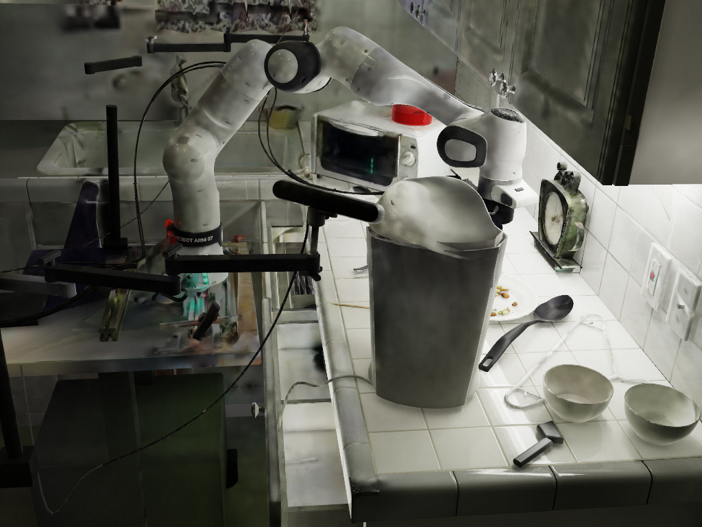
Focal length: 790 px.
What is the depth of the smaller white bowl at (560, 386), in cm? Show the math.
Real size: about 11.9 cm
Opposite edges: (543, 393), (613, 393)
Apparent size = 613 - 543 = 70 px
Distance from the camera = focal length * real size / apparent size = 790 * 11.9 / 70 = 134.3 cm
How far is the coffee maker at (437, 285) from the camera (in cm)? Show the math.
Real size: about 39.8 cm
Opposite edges: (437, 176), (437, 408)
Apparent size = 408 - 176 = 232 px
Distance from the camera = focal length * real size / apparent size = 790 * 39.8 / 232 = 135.5 cm
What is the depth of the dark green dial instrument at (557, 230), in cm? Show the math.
Real size: about 25.8 cm
Opposite edges: (553, 270), (565, 162)
Apparent size = sqrt((565 - 553)^2 + (270 - 162)^2) = 109 px
Distance from the camera = focal length * real size / apparent size = 790 * 25.8 / 109 = 187.0 cm
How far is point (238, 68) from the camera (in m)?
1.725
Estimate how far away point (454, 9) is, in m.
1.752
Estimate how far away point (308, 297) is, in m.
1.993
